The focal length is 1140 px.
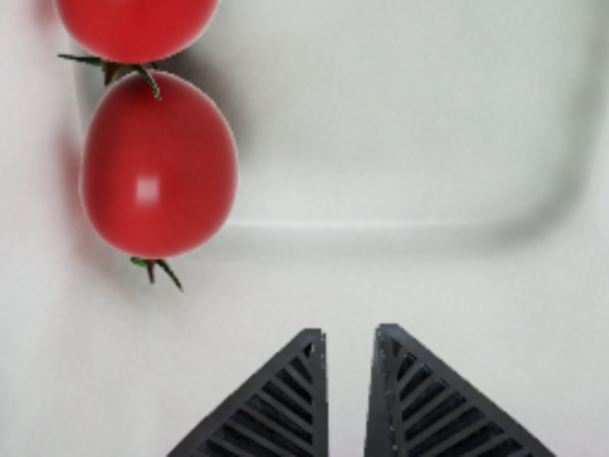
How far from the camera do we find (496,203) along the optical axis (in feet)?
0.806

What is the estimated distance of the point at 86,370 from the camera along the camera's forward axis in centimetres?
20.5

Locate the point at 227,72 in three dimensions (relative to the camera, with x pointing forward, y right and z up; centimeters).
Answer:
(22.9, -1.5, 3.0)

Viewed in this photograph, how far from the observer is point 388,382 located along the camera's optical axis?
149 mm

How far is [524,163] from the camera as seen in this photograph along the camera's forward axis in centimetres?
24.0

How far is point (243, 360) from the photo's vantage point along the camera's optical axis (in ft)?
0.720

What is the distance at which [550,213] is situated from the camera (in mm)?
244

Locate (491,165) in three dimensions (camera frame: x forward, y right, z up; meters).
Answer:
(0.241, 0.039, 0.013)

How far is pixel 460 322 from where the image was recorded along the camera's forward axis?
0.229m

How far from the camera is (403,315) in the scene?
0.758 ft

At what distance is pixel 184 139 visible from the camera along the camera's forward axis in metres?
0.211

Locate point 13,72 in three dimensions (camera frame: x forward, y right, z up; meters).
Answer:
(0.180, -0.045, 0.024)
